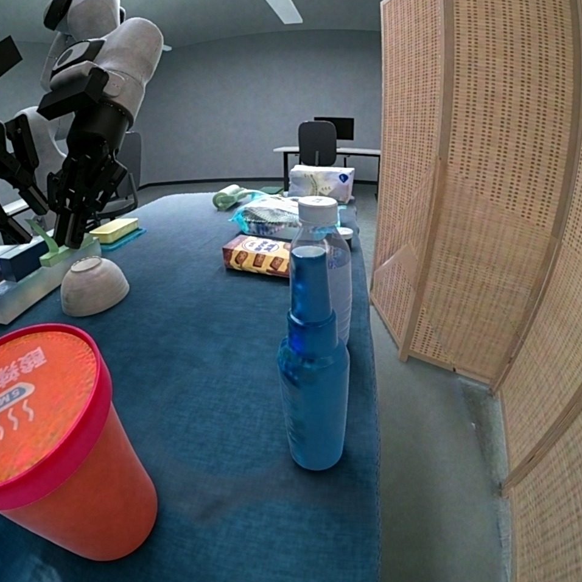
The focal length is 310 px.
Q: Compute the depth of the blue spray bottle @ (x=320, y=433) in camera coordinates.
A: The depth is 17.3 cm.
Q: Taking depth into account, what's the distance between the blue spray bottle @ (x=320, y=433) and the spot at pixel (x=54, y=72)?
A: About 53.6 cm, straight-line.
Q: The spot at pixel (x=54, y=72) closer than the spot at pixel (x=578, y=391)?
A: yes
Q: I want to know how far the spot at pixel (x=526, y=224) is from the camera.
A: I'd say 84.6 cm.
Q: Along the viewing direction, how far away is the spot at pixel (x=83, y=419)?
A: 9.8 cm from the camera.
Q: How far away from the viewer does the spot at pixel (x=575, y=302) sit?
A: The depth is 63.7 cm.
